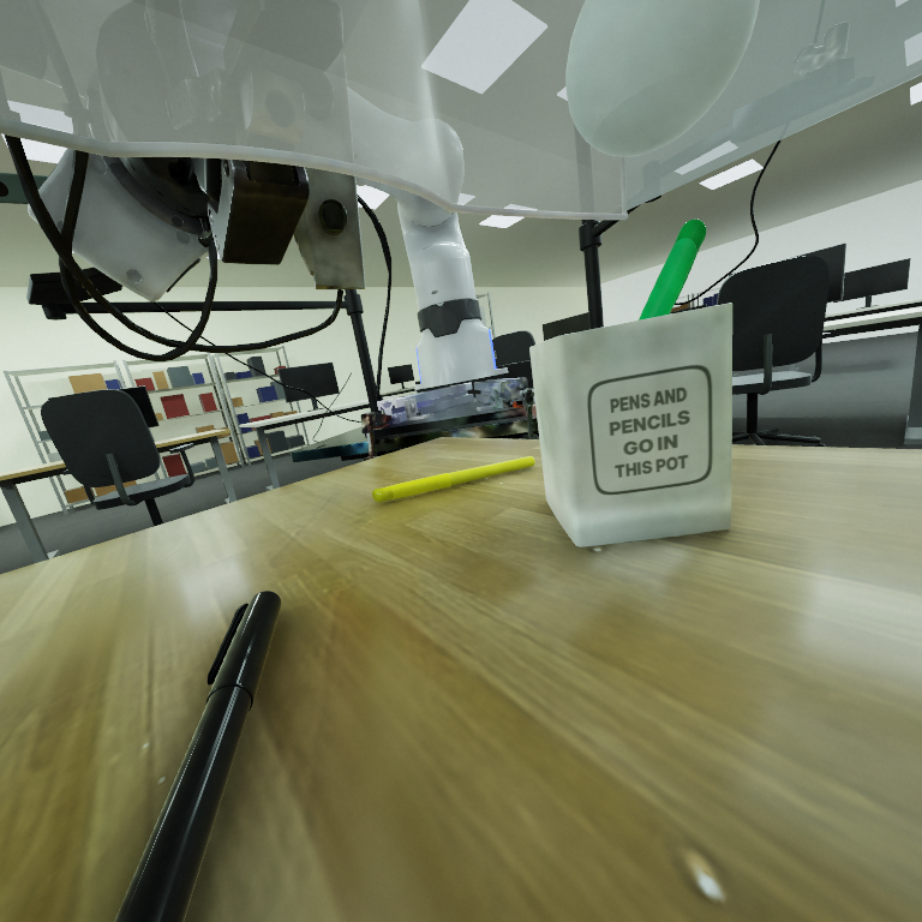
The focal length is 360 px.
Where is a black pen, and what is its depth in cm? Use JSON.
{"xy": [167, 874], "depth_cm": 6.5}
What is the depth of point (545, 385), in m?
0.179
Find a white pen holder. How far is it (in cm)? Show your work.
Pixel: (610, 468)
Edge pixels: (630, 321), (654, 538)
Span in pixels = √((654 − 630)² + (538 − 321)²) = 218 px
Actual span ≈ 9.4 cm
Depth = focal length × actual span ÷ span in pixels = 360 × 9.4 ÷ 218 = 15.5 cm
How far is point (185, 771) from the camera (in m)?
0.083
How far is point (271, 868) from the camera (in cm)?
7.2
